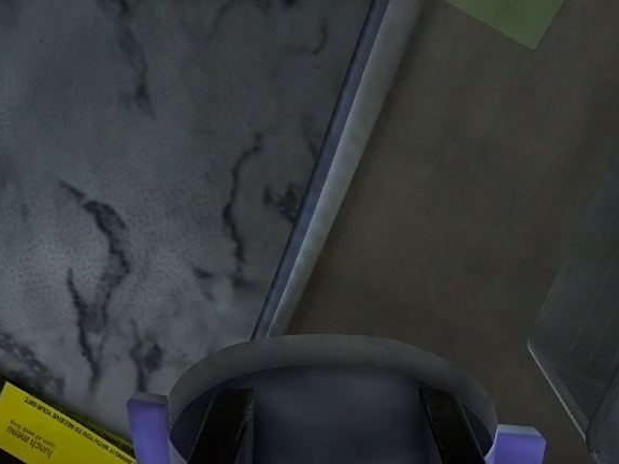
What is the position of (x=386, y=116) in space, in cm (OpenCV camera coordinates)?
(3.6, -5.4, 32.6)

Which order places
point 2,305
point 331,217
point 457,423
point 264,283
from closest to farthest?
point 457,423 → point 331,217 → point 264,283 → point 2,305

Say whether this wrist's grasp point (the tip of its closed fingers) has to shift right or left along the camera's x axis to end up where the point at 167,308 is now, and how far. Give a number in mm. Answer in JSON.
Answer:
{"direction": "left", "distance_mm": 76}

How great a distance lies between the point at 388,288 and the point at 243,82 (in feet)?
0.400

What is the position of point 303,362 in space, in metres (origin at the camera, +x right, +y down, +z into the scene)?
(-0.001, 0.024, 0.125)

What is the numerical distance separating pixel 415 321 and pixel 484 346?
3.4 cm

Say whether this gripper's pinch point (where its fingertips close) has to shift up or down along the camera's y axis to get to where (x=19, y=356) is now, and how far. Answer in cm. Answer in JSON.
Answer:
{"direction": "down", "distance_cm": 2.7}

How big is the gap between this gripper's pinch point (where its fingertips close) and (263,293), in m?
0.218

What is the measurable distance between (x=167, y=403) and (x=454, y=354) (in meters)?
0.239

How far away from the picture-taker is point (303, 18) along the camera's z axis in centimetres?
33.1

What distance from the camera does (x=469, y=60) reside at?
1.045 ft

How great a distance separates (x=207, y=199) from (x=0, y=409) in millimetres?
156

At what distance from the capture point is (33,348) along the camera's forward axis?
36.4 centimetres

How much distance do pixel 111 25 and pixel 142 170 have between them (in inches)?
2.87

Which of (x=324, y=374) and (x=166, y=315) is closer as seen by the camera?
(x=324, y=374)

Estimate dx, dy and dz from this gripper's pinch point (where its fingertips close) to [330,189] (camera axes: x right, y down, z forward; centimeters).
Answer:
(0.4, -5.3, 13.6)

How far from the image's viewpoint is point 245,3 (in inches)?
13.19

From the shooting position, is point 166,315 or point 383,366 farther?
point 166,315

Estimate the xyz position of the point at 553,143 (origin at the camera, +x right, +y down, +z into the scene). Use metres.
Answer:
(0.112, -0.041, 0.315)

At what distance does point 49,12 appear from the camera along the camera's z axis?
1.148 feet

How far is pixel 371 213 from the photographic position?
0.330m

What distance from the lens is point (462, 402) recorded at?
0.119m

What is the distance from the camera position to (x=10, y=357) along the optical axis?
0.367 metres

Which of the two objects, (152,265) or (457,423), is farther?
(152,265)

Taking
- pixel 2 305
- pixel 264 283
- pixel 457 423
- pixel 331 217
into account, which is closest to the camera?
pixel 457 423

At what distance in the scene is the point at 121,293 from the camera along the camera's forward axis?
0.355 meters

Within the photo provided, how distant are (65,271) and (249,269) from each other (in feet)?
0.317
